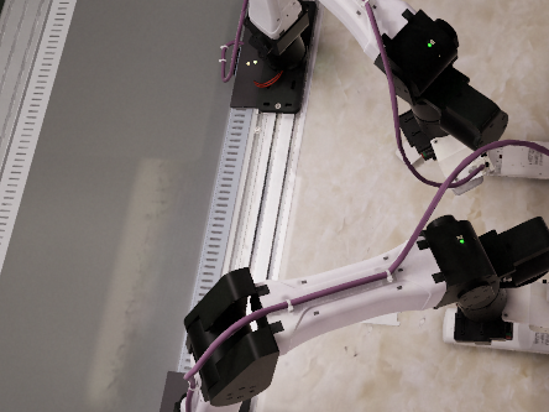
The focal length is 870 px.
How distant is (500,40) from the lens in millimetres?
1314

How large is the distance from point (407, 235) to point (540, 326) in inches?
12.05

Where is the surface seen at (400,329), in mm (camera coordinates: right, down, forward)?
(174, 172, 1191)

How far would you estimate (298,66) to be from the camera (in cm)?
136.8

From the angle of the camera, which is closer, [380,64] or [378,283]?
[378,283]

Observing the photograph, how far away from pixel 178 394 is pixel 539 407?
49.8cm

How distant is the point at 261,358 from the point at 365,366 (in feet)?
1.441

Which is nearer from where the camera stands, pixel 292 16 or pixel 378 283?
pixel 378 283

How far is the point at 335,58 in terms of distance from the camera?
4.521 feet

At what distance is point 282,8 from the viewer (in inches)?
46.37

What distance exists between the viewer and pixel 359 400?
117.0 cm

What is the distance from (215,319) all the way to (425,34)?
15.17 inches

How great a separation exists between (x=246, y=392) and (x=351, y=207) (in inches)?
18.94

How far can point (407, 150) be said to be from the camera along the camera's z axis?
50.07 inches

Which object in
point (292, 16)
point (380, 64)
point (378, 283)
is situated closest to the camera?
point (378, 283)

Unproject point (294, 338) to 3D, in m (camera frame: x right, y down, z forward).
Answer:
(0.019, 0.123, 0.804)

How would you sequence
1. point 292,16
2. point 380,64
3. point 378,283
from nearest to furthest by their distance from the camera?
point 378,283, point 380,64, point 292,16

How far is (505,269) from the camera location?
88.6cm

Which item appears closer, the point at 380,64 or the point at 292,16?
the point at 380,64

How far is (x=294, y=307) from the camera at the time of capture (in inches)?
31.64

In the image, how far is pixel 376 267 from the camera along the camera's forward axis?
83.2 cm

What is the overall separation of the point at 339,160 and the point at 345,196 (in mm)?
60

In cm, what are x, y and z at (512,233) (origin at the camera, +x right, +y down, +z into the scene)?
(25.0, 2.9, 89.7)
